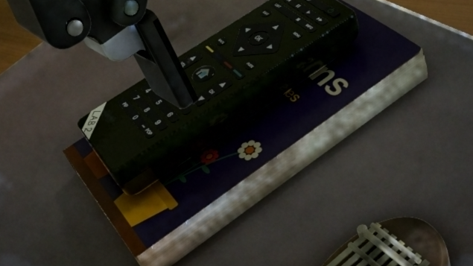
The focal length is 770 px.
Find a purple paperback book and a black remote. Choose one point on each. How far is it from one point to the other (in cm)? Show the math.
Purple paperback book: at (321, 97), depth ~ 41.9 cm
Black remote: at (290, 39), depth ~ 42.6 cm
Difference in the image plane ~ 3.5 cm
Depth difference = 42.6 - 41.9 = 0.7 cm
Distance = sqrt(difference in the image plane**2 + depth difference**2) = sqrt(3.5**2 + 0.7**2) = 3.6 cm
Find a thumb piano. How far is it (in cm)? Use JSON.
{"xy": [411, 256], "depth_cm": 33.5}
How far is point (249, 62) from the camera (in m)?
0.421
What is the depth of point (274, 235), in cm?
38.8
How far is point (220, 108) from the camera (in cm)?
40.6
